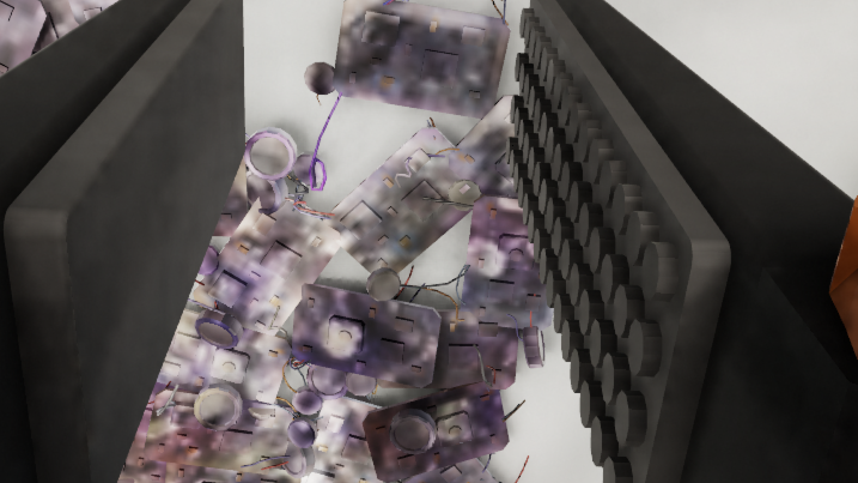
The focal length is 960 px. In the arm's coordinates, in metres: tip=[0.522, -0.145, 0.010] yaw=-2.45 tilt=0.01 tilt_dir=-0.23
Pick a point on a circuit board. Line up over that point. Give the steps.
Circuit board: at (384, 35)
Spot straight below the gripper: (383, 7)
Offset right in the picture ≈ 0.000 m
Offset up in the picture ≈ -0.003 m
Picture right, in the arm's axes = (cos(yaw), sin(yaw)) = (cos(-2.45), sin(-2.45)) = (-0.770, -0.638)
Picture up, in the arm's axes = (-sin(yaw), cos(yaw)) = (0.638, -0.770)
Move = offset right * picture right + offset up * picture up = 0.000 * (-0.770, -0.638) + (-0.003) * (0.638, -0.770) = (-0.002, 0.002) m
Target = tip + move = (0.522, -0.145) + (-0.002, 0.002) = (0.520, -0.143) m
Distance to move = sqrt((-0.002)^2 + 0.002^2) = 0.003 m
Lined up to begin with (within 0.02 m)? 0.003 < 0.02, so yes
